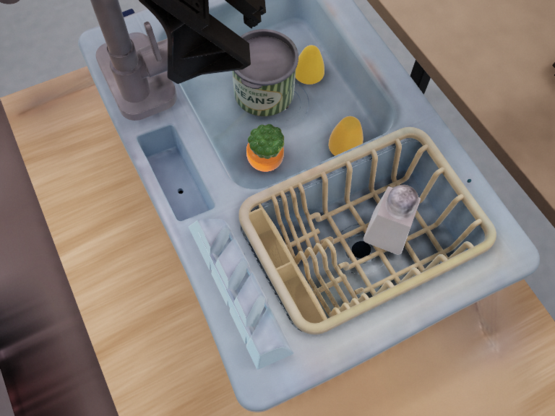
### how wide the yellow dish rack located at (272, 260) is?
roughly 129 millimeters

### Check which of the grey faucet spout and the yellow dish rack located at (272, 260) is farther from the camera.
The farther one is the yellow dish rack.

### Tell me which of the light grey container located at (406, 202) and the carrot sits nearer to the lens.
The light grey container is closer to the camera.

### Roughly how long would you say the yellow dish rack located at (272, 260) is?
My estimate is 184 millimeters.

